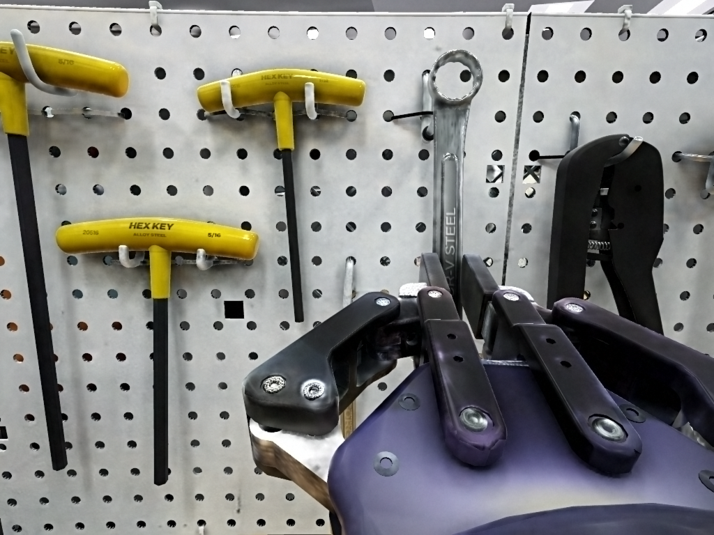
### What's the distance from my viewpoint to point column 514, row 143 (millimeters)?
Maybe 247 mm.

### What's the distance from my viewpoint to point column 550, row 343 (millimeters)?
Maybe 95 mm.

### What's the distance from my viewpoint to the silver wrench seen at column 454, row 138 (millimeters)?
Maybe 173 mm.

### What's the distance from my viewpoint to point column 111, row 520 (millimeters)?
Maybe 303 mm.

### What's the distance from my viewpoint to point column 632, row 282 (millimeters)?
Maybe 214 mm.

### What's the distance from my viewpoint to point column 503, row 34 (millimeters)?
Maybe 239 mm.

